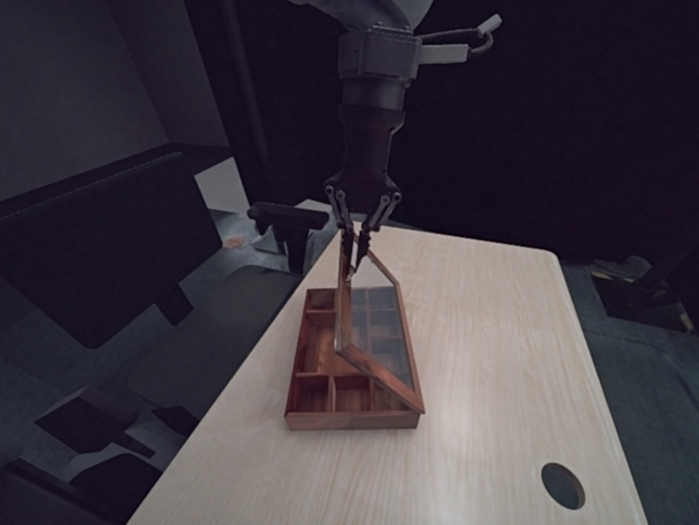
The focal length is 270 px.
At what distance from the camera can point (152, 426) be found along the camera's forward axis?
806 mm

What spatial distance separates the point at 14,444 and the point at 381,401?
0.774 metres

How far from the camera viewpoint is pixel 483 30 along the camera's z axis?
0.213 meters

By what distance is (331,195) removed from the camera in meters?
0.302

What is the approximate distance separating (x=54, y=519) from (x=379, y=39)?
0.937 metres

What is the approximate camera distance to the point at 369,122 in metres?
0.257

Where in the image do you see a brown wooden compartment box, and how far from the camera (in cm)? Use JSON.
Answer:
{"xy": [327, 383], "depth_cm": 43.6}

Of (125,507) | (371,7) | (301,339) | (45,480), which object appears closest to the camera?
(371,7)

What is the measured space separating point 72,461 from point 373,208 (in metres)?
1.075

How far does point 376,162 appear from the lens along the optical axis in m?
0.283

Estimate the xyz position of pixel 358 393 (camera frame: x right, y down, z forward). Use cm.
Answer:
(1.6, 22.3, 44.5)

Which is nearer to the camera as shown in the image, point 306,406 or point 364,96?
point 364,96

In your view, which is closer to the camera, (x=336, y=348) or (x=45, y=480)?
(x=336, y=348)

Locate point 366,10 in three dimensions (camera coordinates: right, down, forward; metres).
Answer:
(0.014, -0.206, 0.222)

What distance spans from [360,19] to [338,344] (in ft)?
0.968

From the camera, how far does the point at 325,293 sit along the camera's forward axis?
575mm

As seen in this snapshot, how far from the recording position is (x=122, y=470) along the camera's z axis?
2.289 feet

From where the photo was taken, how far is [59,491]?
0.538 m
